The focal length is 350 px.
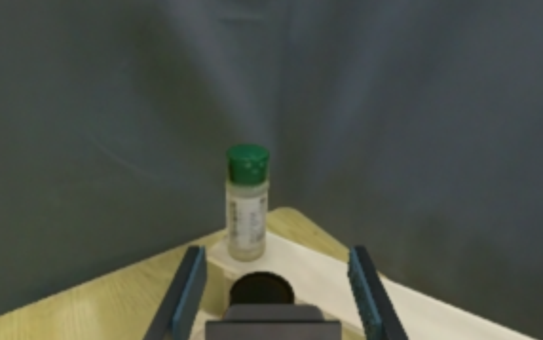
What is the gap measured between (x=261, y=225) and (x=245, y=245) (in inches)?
0.88

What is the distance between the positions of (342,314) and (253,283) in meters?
0.08

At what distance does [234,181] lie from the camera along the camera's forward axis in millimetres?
272

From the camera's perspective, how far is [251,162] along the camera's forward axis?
261mm

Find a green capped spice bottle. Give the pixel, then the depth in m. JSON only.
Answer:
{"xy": [247, 202], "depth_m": 0.277}

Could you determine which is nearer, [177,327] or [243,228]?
[177,327]

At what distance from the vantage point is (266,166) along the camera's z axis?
0.27 metres

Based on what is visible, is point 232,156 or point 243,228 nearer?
point 232,156

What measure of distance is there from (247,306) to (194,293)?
0.09 metres

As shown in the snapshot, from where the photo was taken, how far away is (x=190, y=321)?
0.15 meters

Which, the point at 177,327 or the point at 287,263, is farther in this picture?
the point at 287,263

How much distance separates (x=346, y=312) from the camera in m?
0.26

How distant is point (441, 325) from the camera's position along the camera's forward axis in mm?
257

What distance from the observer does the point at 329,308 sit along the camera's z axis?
267 mm

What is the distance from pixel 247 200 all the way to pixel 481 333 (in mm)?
196

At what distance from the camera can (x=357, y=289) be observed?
0.540ft

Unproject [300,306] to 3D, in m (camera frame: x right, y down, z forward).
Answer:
(0.007, 0.033, 0.085)

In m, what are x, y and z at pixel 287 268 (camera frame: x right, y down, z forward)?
(0.014, 0.085, 0.303)
